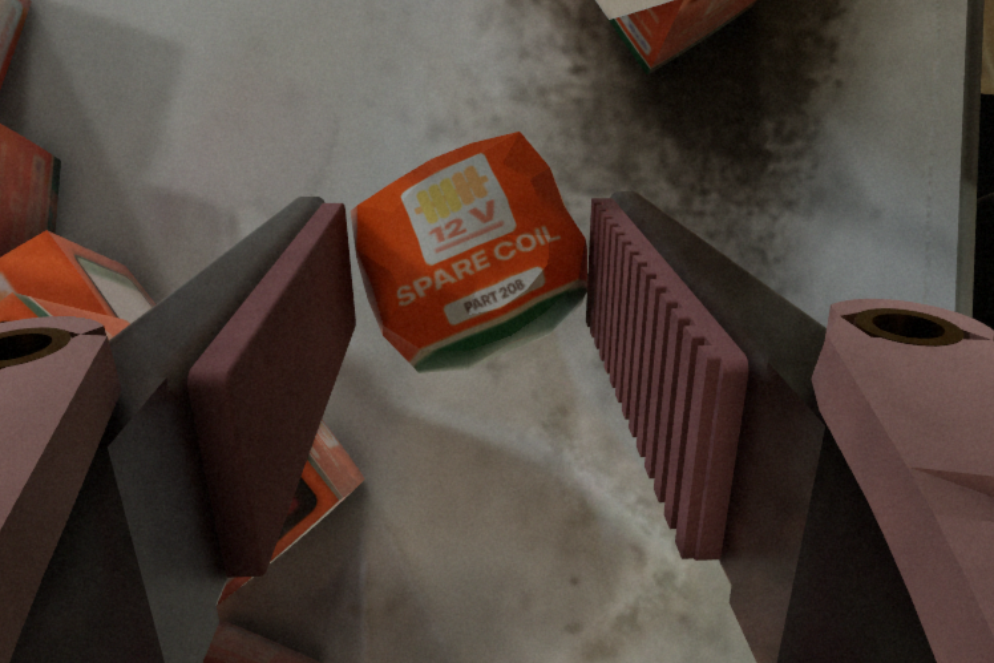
Query: how wide is the orange package @ x=424, y=253, more than 4.9 centimeters? Write 1 for yes and 0 for no.
Result: 0
